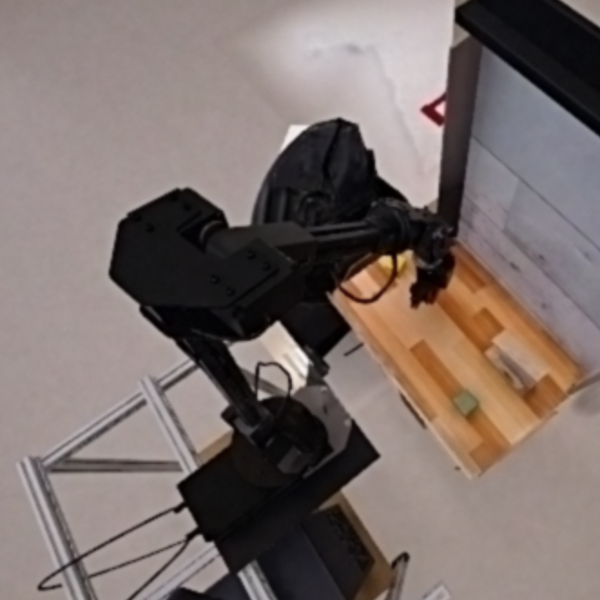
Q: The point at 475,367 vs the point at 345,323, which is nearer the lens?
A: The point at 475,367, I think.
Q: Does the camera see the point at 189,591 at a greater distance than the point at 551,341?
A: No
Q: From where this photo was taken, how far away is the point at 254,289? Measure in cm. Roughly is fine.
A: That's 22 cm.
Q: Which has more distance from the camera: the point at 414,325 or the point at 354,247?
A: The point at 414,325, by depth.
